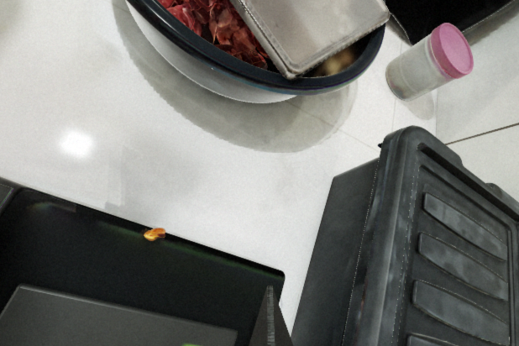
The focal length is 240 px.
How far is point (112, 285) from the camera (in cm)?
18.0
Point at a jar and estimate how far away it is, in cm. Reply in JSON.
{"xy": [426, 73], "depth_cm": 45.1}
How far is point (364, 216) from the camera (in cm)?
28.8
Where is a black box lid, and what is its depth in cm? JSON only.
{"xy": [437, 327], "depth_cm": 24.4}
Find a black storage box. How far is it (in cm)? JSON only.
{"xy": [327, 339], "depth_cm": 25.7}
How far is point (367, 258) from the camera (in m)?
0.236
